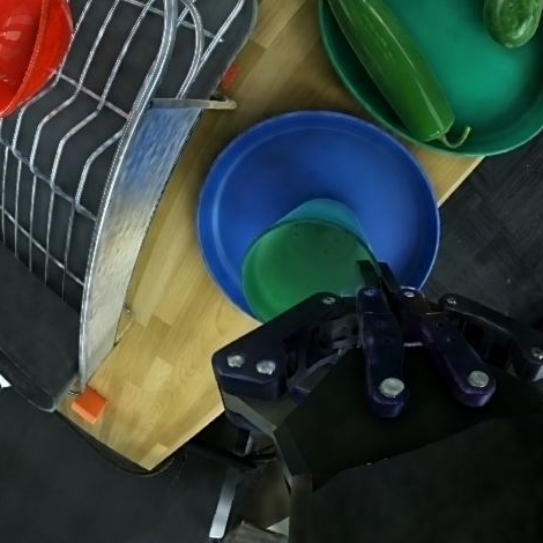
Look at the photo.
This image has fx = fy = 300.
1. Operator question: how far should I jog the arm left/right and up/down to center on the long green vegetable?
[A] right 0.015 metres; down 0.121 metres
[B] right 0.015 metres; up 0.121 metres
[B] right 0.015 metres; up 0.121 metres
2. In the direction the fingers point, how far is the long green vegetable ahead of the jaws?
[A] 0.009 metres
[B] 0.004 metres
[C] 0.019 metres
[C] 0.019 metres
